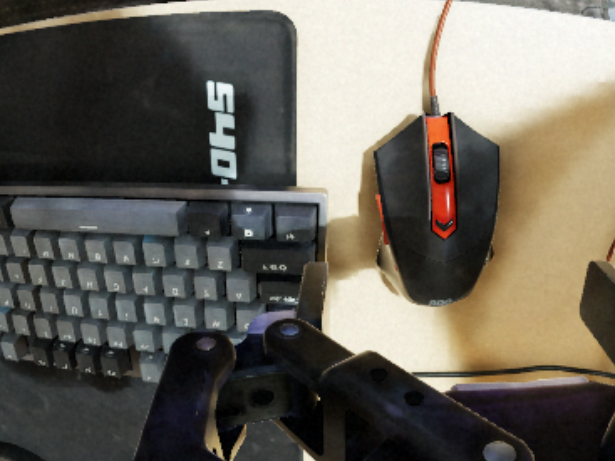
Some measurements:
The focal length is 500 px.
**I need to center on the spot at pixel (52, 305). Shift left or right?**
left

**Does the spot at pixel (573, 321) lie on the left-hand or right-hand side of the gripper?**
right

**how far is the spot at pixel (573, 321) in front of gripper along the direction its pointing
[inches]**
5.1 in

